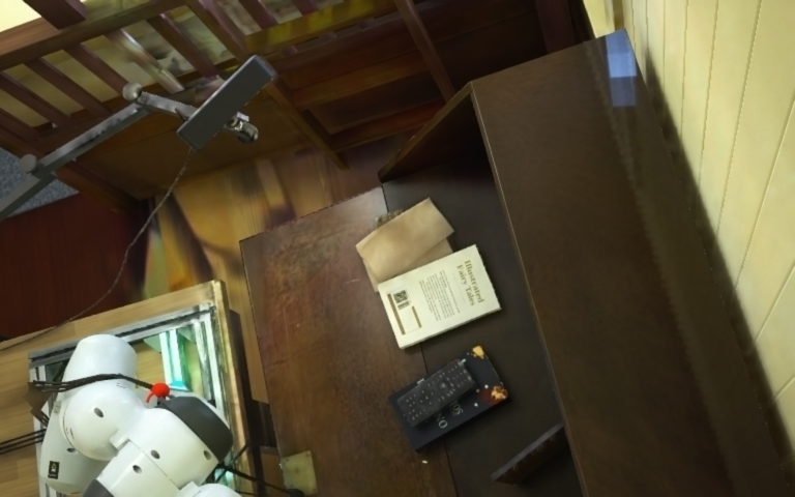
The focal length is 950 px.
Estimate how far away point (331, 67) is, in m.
2.50
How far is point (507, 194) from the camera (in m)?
1.51
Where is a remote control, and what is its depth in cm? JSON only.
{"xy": [419, 405], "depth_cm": 166.4}
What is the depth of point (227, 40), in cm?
204.0
